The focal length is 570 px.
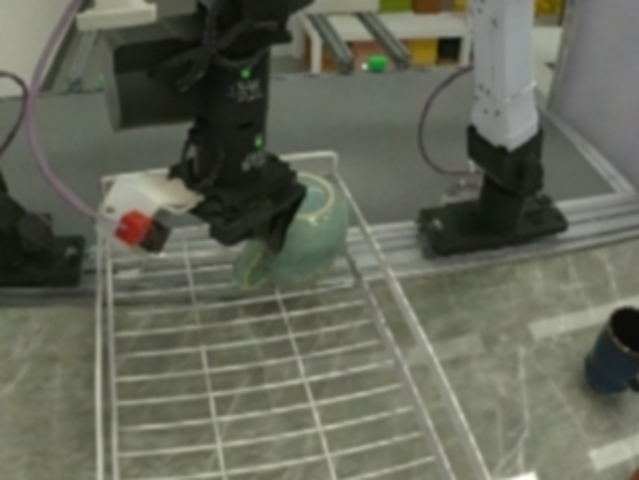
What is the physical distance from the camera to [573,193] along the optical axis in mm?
810

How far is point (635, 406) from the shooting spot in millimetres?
543

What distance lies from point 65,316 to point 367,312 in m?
0.333

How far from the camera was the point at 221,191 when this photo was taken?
0.421 metres

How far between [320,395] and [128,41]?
14.74 inches

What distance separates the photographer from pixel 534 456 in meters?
0.504

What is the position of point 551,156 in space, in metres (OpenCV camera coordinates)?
(0.384, -0.119, 0.884)

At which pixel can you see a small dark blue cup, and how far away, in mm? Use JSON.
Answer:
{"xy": [621, 357], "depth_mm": 506}

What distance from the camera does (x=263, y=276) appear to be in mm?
566

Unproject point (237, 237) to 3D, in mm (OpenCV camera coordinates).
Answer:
(-60, -1, 415)

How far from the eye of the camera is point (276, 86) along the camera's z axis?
103.2cm

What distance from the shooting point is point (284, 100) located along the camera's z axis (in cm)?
98.9

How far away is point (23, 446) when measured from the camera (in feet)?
1.515

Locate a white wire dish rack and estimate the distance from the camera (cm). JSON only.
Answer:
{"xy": [431, 361], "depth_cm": 45.5}

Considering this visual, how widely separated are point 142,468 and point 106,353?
14.2cm

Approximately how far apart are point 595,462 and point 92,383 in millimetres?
503
